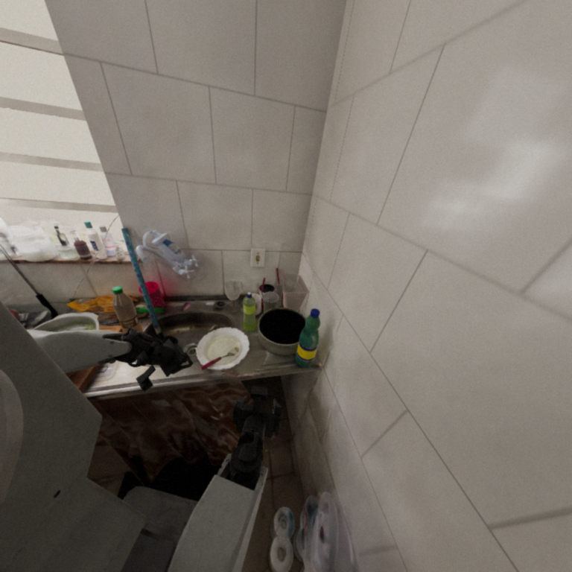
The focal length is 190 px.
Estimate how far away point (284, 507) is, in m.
0.948
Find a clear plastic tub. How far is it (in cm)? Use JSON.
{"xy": [299, 293], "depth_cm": 97.6}
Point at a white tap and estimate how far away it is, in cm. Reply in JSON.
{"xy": [176, 258], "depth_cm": 87.2}
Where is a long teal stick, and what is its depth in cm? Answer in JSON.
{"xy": [156, 326], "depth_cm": 88.3}
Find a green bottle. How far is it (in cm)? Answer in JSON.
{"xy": [303, 357], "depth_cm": 80.8}
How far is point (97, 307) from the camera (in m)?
0.947
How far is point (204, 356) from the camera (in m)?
0.801
